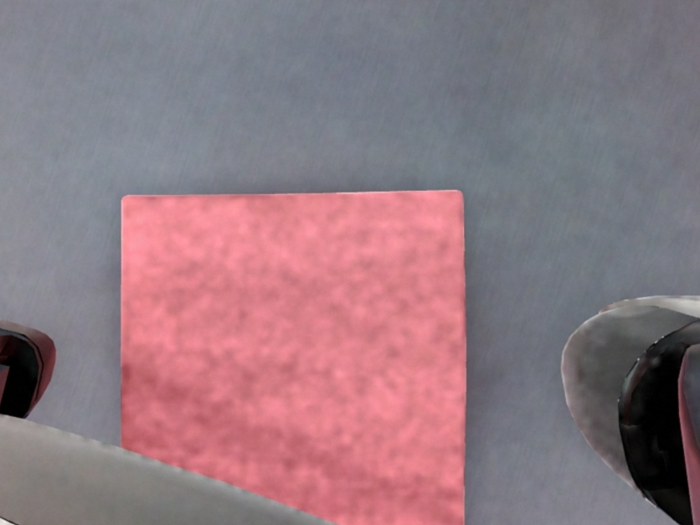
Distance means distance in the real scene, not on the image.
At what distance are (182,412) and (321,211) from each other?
0.041 m

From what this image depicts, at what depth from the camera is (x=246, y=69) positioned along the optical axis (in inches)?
7.25

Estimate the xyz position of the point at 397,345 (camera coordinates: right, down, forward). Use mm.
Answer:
(8, 14, 123)

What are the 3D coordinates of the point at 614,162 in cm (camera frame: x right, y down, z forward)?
(6.7, -2.5, 18.7)

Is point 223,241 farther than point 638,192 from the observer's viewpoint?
No

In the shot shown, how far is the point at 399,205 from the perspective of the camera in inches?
4.88

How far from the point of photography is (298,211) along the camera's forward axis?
0.405 feet

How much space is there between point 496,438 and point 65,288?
115 mm

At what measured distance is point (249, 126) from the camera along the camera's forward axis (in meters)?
0.184

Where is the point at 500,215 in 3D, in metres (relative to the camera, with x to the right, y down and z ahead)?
(0.038, -0.012, 0.186)

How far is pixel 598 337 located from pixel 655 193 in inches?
3.36

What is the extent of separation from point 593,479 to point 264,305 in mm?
108

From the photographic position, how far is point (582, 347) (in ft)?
0.392

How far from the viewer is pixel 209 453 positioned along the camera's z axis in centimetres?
12.2

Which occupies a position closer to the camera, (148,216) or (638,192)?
(148,216)

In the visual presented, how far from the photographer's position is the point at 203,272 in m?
0.122

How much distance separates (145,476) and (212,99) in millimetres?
161

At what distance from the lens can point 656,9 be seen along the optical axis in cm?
18.9

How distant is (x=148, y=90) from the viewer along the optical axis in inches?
7.21

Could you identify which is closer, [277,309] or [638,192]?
[277,309]

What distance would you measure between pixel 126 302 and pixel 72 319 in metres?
0.067
